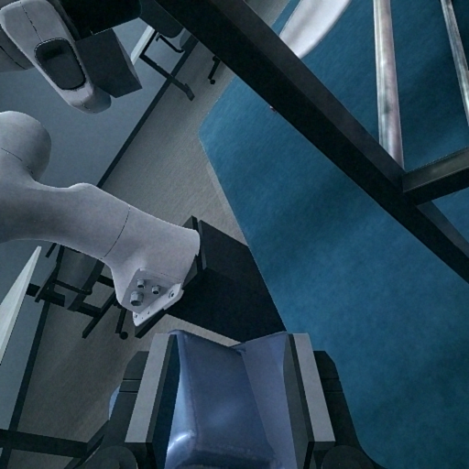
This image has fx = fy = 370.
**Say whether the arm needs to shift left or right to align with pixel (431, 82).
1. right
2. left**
1

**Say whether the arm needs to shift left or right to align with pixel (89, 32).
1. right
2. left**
2

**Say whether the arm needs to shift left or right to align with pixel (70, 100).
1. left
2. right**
1

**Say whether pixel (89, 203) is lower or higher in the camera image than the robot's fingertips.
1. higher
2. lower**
1

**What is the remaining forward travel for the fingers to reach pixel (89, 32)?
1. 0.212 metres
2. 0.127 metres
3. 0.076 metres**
1

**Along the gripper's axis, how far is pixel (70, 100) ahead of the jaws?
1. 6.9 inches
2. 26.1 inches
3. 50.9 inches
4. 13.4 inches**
1

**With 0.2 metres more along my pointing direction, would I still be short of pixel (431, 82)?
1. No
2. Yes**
2

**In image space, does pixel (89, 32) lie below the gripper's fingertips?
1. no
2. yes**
1

